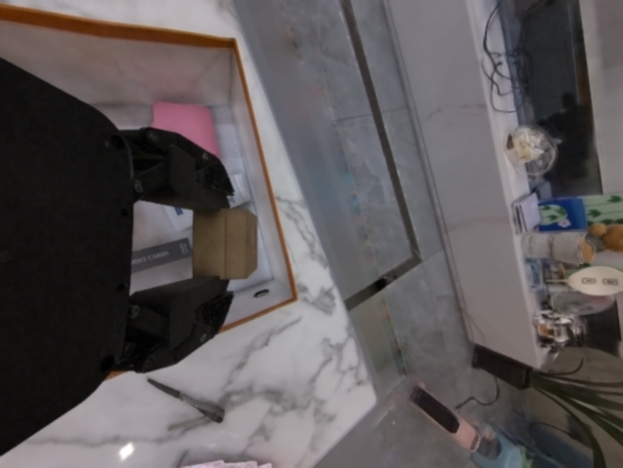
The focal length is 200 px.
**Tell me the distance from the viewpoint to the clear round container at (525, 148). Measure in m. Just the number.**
0.823

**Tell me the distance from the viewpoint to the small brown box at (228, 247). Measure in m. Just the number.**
0.162

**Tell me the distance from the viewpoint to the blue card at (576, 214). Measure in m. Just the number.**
0.836

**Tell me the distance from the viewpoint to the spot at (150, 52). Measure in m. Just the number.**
0.201

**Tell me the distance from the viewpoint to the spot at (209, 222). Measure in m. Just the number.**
0.161

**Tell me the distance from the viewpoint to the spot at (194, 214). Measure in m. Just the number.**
0.160

